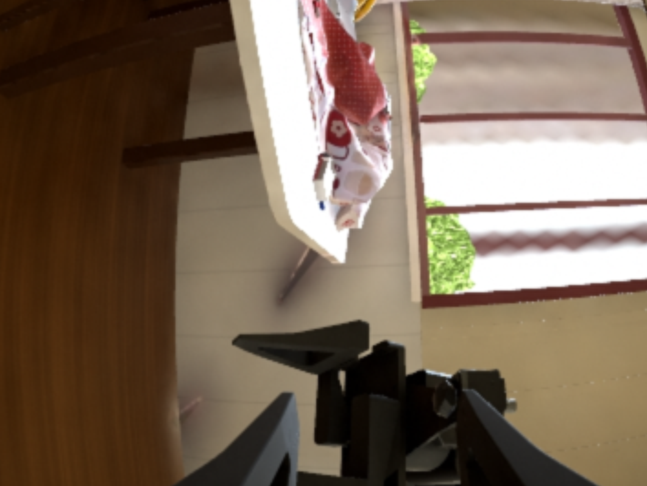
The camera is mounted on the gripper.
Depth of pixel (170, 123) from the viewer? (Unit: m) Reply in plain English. 1.78 m from the camera.
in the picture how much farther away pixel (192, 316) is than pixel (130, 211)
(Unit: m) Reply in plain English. 0.26 m behind.
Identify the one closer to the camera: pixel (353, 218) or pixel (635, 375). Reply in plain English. Pixel (353, 218), it seems.
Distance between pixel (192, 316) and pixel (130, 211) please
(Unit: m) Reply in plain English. 0.51 m or so.
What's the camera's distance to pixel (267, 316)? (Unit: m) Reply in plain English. Maybe 1.70 m.
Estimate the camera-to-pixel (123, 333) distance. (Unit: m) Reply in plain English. It's 1.40 m away.
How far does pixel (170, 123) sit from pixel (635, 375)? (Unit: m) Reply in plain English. roughly 2.15 m
